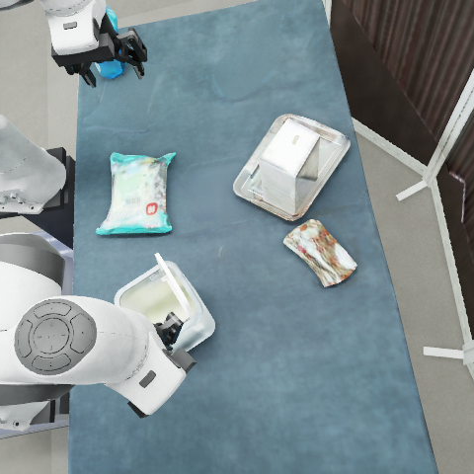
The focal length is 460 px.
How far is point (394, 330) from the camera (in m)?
0.939
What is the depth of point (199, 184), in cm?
112.2
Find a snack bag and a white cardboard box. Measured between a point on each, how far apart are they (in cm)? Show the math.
Snack bag: pixel (327, 265), depth ≈ 97.8 cm
White cardboard box: pixel (284, 156), depth ≈ 90.1 cm
Offset across the image ≈ 23.9 cm
Depth offset = 97.8 - 90.1 = 7.7 cm
Distance = √(offset across the image² + depth offset²) = √(23.9² + 7.7²) = 25.1 cm
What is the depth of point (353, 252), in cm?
100.9
